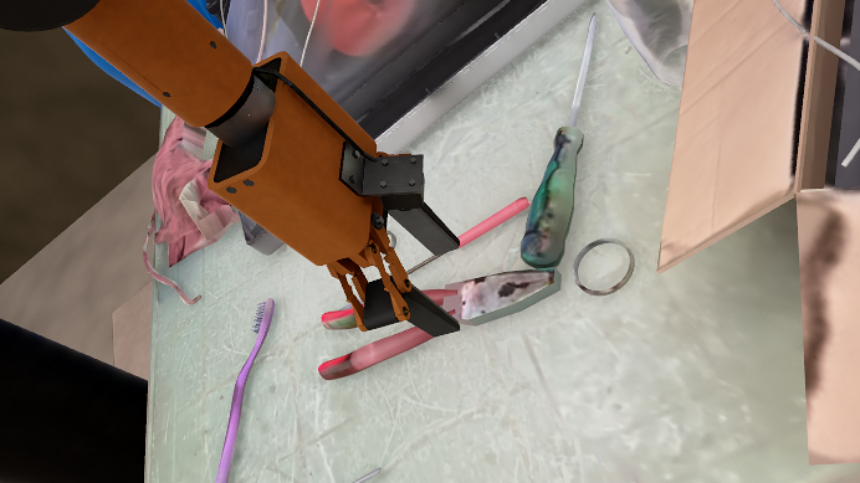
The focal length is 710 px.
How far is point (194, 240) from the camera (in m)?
0.760
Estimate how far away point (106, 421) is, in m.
0.779
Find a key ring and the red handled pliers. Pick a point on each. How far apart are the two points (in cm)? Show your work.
Key ring: pixel (594, 243), depth ≈ 50.5 cm
Red handled pliers: pixel (474, 302), depth ≈ 52.1 cm
Difference across the image ≈ 9.5 cm
Depth difference = 52.1 − 50.5 = 1.6 cm
Straight-line distance = √(difference across the image² + depth difference²) = √(9.5² + 1.6²) = 9.6 cm
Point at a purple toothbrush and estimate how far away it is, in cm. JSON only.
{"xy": [229, 438], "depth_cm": 58.6}
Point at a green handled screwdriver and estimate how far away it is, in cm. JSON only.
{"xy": [558, 186], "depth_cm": 51.9}
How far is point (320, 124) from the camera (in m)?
0.383
